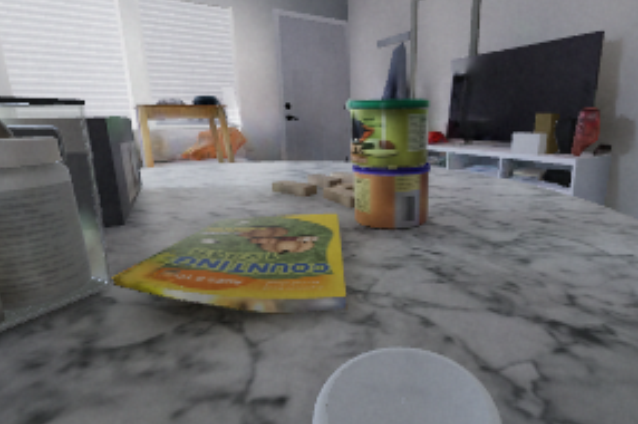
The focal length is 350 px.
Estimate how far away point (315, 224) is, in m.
0.354
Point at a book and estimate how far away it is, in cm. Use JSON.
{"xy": [271, 268], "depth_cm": 24.6}
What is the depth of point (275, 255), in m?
0.271
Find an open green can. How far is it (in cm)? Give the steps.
Location: (375, 130)
Edges: (350, 138), (428, 138)
Apparent span = 428 - 350 = 78 px
True span ≈ 8.0 cm
Depth = focal length · true span / apparent span = 350 · 8.0 / 78 = 35.9 cm
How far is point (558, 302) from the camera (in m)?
0.221
